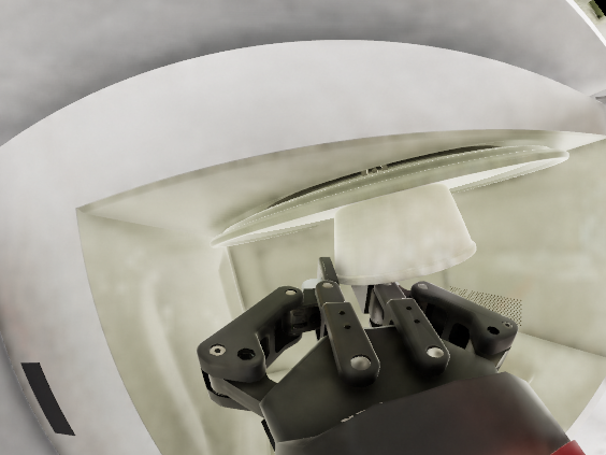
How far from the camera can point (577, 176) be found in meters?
0.145

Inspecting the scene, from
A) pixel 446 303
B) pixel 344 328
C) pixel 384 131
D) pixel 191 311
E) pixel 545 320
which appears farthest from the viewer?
pixel 545 320

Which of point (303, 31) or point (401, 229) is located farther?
point (401, 229)

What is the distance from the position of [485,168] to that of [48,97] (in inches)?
5.68

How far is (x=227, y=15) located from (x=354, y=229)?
0.366 feet

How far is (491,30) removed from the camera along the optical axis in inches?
2.81

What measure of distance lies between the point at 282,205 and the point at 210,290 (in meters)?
0.133

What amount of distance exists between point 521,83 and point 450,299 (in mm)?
100

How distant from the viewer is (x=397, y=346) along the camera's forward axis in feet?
0.279

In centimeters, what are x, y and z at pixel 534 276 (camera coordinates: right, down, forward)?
(25.2, 5.0, 20.9)

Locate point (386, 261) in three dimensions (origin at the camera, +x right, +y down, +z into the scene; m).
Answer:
(0.040, 0.016, 0.123)

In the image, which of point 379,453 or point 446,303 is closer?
point 379,453

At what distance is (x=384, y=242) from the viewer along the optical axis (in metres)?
0.125

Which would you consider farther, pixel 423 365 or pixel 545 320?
pixel 545 320

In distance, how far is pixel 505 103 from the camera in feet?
0.217

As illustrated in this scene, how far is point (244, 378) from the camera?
74 mm

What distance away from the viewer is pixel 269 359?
0.103 meters

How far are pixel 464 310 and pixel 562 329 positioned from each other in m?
0.220

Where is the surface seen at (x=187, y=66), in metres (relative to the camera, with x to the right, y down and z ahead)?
(-0.026, -0.037, 0.049)

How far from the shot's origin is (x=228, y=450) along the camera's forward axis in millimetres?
92

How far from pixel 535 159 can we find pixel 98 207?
0.137m

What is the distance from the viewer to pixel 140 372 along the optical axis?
0.052 meters

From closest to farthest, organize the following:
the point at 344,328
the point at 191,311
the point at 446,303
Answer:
the point at 344,328 < the point at 446,303 < the point at 191,311
